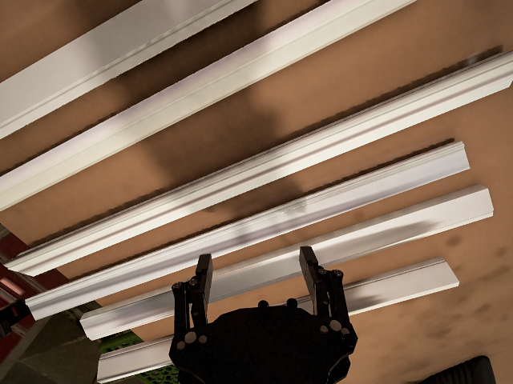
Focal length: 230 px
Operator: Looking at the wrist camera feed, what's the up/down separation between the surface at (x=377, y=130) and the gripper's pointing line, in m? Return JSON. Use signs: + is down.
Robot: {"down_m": -0.085}
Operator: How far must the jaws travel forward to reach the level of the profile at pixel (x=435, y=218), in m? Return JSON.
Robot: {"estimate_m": 0.055}
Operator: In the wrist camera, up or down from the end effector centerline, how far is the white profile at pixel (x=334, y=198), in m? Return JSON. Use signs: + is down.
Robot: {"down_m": -0.019}
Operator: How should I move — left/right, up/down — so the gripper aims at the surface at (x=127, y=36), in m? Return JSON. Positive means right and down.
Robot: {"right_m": -0.083, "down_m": -0.150}
